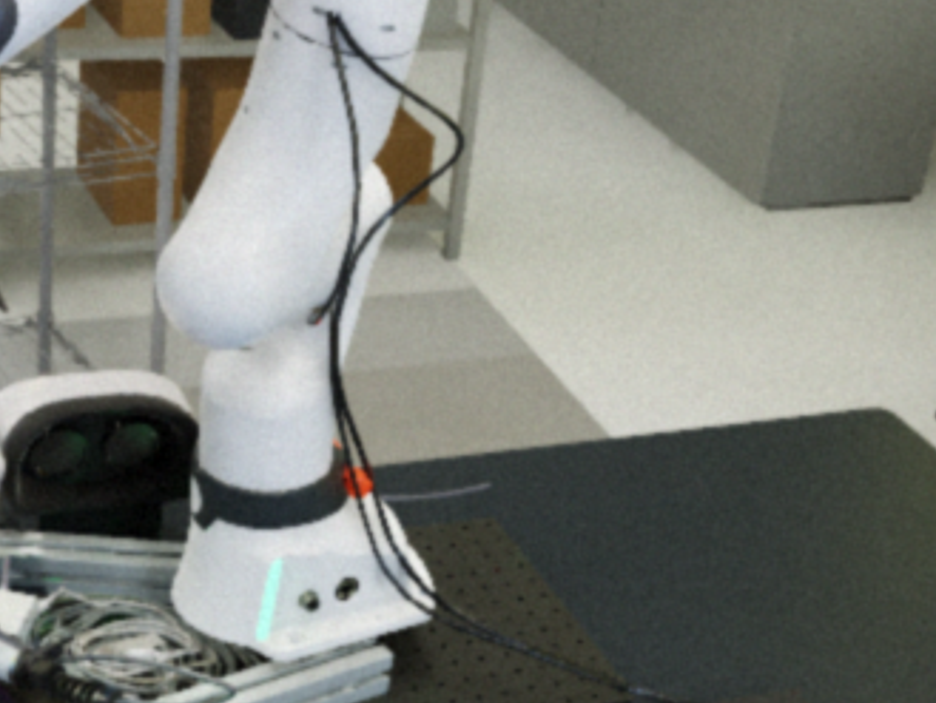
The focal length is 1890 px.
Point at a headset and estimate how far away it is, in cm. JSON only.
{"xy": [75, 431], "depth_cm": 168.8}
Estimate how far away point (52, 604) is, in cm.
164.9
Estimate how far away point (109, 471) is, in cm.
173.3
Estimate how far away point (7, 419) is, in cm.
165.8
